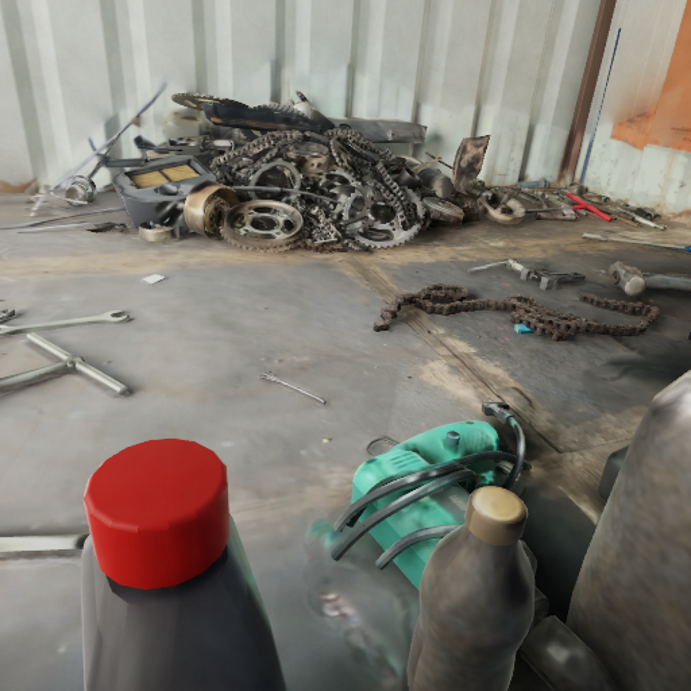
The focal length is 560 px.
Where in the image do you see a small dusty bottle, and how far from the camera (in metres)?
(491, 625), 0.270 metres

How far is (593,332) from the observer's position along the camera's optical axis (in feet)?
2.693

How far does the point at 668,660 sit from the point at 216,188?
0.994 m

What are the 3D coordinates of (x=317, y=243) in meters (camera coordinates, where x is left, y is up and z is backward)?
(0.053, 0.195, -1.068)

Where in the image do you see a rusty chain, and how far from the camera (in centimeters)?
[536, 311], 84.1 centimeters

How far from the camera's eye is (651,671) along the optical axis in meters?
0.296

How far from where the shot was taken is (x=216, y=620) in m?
0.150

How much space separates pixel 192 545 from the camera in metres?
0.146

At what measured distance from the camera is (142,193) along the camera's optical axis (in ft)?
3.609

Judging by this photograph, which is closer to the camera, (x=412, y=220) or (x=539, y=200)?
(x=412, y=220)

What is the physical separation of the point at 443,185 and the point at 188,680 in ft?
4.234

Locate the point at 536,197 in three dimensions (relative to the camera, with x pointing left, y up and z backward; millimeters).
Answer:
(-548, 424, -1599)

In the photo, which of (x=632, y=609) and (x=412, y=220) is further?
(x=412, y=220)

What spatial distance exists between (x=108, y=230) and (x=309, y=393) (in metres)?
0.711

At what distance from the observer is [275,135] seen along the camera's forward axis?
127.6 centimetres

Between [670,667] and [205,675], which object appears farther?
[670,667]

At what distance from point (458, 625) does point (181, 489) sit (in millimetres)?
189

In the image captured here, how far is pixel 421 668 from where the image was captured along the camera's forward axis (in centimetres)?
30.9

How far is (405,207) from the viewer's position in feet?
3.749

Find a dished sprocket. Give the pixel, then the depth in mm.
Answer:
[284, 236], 1066 mm

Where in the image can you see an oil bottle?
(165, 548)
